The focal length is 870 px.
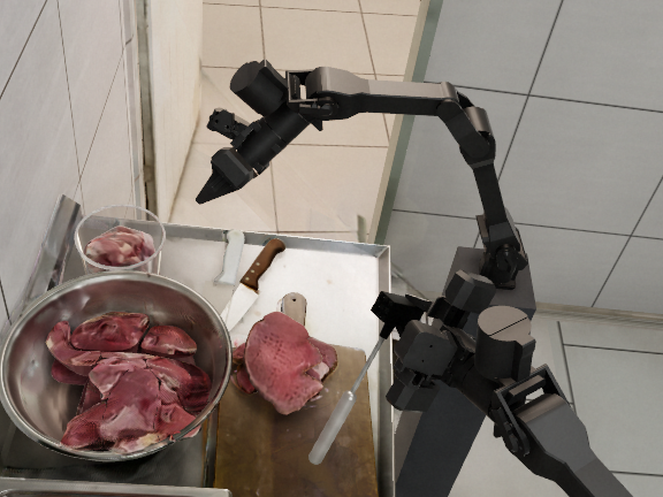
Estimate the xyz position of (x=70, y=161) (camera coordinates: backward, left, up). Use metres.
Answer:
(-1.641, 0.486, 0.162)

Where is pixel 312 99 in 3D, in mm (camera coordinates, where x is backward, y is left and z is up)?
(-1256, 27, 216)

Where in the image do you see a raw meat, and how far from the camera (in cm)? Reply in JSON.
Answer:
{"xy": [189, 391], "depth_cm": 130.8}

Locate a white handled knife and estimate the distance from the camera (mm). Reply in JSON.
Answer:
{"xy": [216, 289], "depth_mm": 1529}

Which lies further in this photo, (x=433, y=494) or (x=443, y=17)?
(x=433, y=494)

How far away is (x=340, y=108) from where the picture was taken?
4.186 ft

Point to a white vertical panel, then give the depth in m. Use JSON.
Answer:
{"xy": [176, 40], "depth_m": 2.471}

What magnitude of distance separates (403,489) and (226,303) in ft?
2.879

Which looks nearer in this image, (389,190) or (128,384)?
(128,384)

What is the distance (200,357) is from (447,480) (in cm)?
93.3

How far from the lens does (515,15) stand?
1.955 meters

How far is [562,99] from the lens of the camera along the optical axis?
83.61 inches

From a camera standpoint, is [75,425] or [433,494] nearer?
[75,425]

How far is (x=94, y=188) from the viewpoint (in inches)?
74.02

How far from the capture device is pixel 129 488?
1.167 meters

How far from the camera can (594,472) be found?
876mm

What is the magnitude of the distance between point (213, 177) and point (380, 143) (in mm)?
1898

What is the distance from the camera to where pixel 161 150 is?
2.475 metres

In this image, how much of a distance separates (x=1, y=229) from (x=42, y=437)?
0.305 m

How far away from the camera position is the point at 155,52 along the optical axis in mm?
2195

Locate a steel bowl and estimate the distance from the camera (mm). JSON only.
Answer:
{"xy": [113, 291], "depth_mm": 1413}

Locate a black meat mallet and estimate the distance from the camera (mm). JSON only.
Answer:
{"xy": [393, 303], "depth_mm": 1051}
